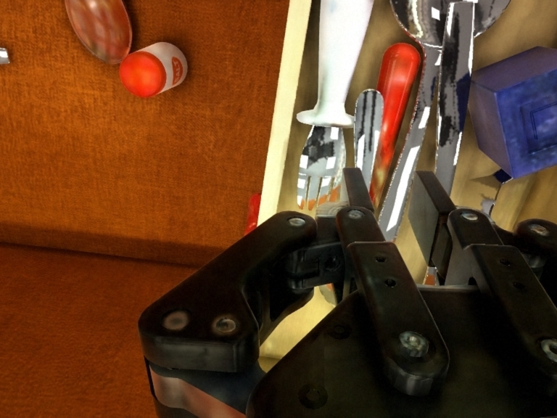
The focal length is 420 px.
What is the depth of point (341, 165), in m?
0.221
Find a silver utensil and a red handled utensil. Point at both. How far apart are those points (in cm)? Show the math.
Silver utensil: pixel (453, 126), depth ≈ 20.2 cm
Red handled utensil: pixel (397, 56), depth ≈ 19.5 cm
Difference across the image ≈ 4.2 cm
Depth difference = 20.2 − 19.5 = 0.7 cm
Distance = √(difference across the image² + depth difference²) = √(4.2² + 0.7²) = 4.3 cm
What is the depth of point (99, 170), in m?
0.360
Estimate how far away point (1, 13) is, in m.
0.305
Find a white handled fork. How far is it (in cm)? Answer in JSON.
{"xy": [348, 31], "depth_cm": 18.8}
